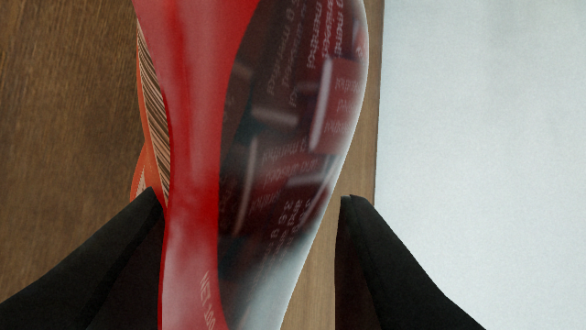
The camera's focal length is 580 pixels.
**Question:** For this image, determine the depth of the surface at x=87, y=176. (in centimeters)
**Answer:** I'd estimate 29.5 centimeters.

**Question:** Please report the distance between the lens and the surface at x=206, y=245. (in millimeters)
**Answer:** The surface at x=206, y=245 sits about 71 millimeters away.

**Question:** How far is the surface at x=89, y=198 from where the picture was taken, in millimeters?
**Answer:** Around 294 millimeters.

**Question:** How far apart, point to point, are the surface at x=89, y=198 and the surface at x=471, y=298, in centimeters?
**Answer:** 34.0 centimeters or so.

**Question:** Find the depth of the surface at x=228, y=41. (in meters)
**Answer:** Maybe 0.065 meters.

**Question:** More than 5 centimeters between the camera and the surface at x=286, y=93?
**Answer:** Yes.

